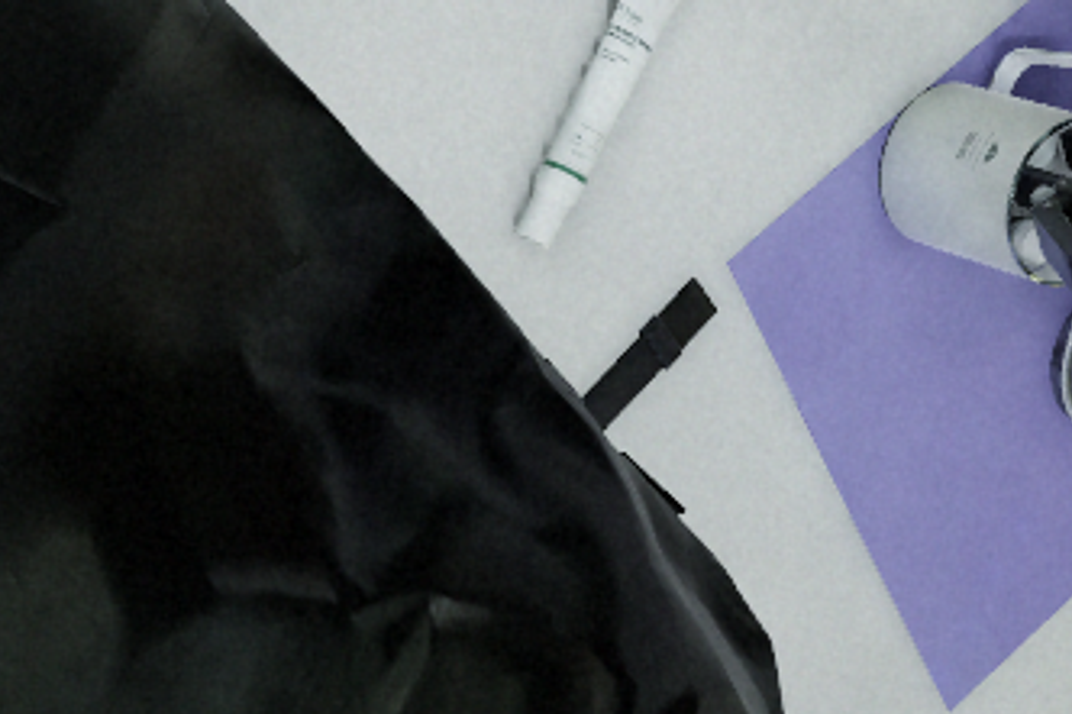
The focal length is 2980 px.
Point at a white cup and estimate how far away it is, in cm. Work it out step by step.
Position in the image: (944, 176)
Edge pixels: (962, 254), (1031, 48)
Apparent size = sqrt((1031 - 962)^2 + (254 - 48)^2) = 217 px
Physical size ≈ 11.4 cm
Distance from the camera = focal length * physical size / apparent size = 2980 * 11.4 / 217 = 156.6 cm
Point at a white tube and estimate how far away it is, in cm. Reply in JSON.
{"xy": [589, 105], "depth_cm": 138.6}
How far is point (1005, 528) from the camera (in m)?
1.65
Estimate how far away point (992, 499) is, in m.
1.64
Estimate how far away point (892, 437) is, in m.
1.58
